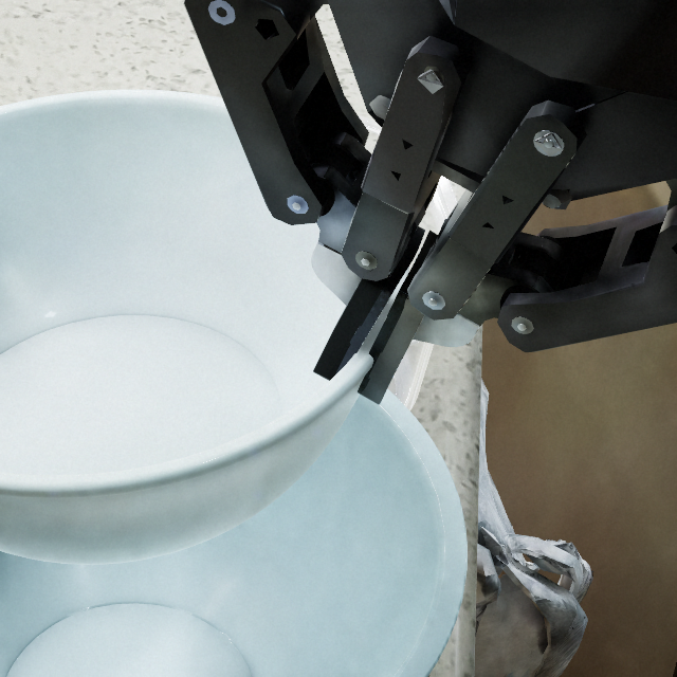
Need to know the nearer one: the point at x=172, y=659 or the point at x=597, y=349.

the point at x=172, y=659

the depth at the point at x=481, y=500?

719 mm

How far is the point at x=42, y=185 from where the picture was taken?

508 mm

